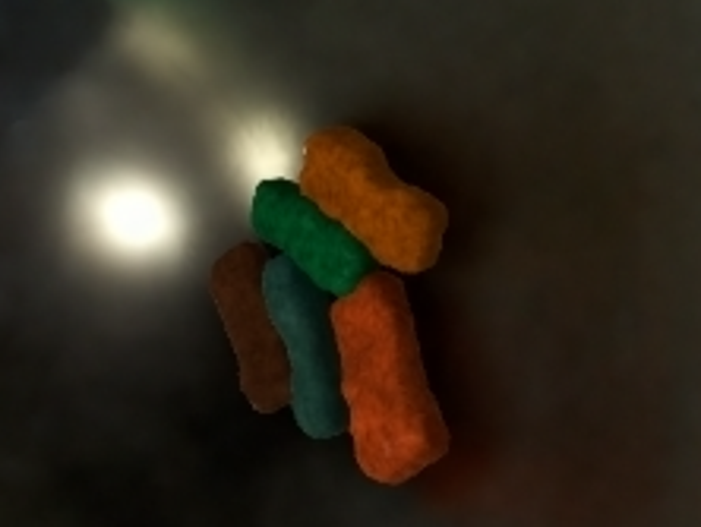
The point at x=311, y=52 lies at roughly 8.8cm from the camera.
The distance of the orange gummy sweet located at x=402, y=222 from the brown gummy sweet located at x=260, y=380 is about 3.8cm.
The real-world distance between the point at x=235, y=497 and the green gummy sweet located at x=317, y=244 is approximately 4.5cm.
